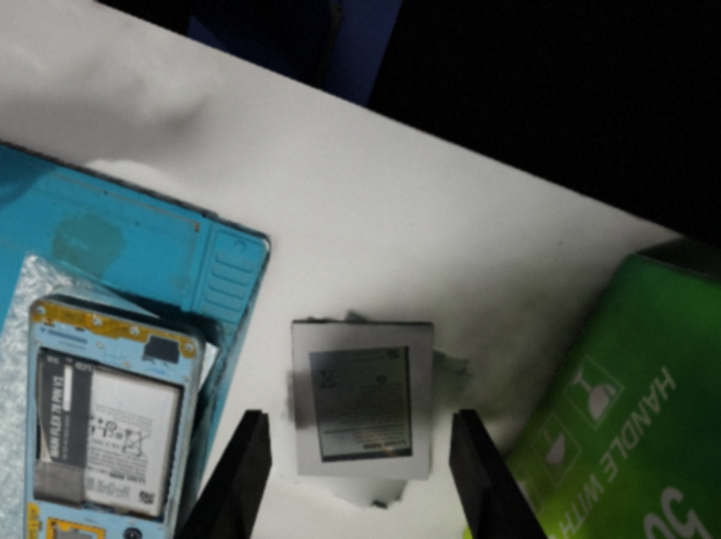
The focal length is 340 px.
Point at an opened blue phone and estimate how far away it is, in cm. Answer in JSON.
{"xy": [119, 422], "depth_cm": 15.7}
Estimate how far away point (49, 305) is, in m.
0.143
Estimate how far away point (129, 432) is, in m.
0.159
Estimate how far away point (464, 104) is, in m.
0.822
